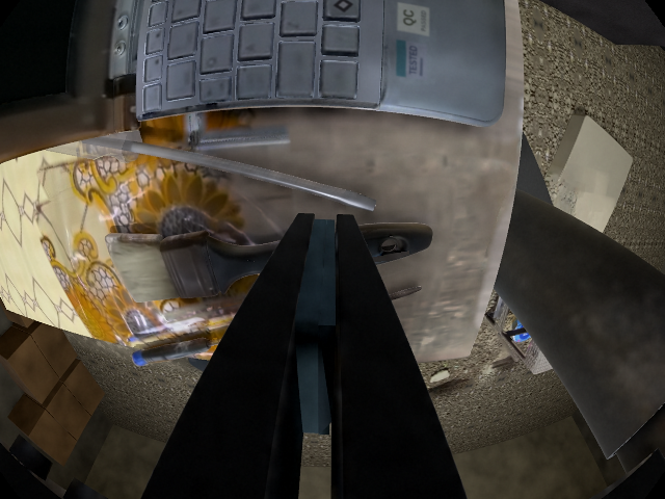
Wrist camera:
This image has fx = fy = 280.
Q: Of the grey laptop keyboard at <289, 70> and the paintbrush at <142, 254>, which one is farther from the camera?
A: the paintbrush
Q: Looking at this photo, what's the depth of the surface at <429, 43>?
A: Roughly 8.6 cm.
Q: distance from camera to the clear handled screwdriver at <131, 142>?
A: Its depth is about 11.0 cm.
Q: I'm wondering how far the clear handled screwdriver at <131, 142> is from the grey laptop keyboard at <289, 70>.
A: About 9.2 cm, straight-line.
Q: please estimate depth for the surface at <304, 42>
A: It's roughly 8.7 cm from the lens.
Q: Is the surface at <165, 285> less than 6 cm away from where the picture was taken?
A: no
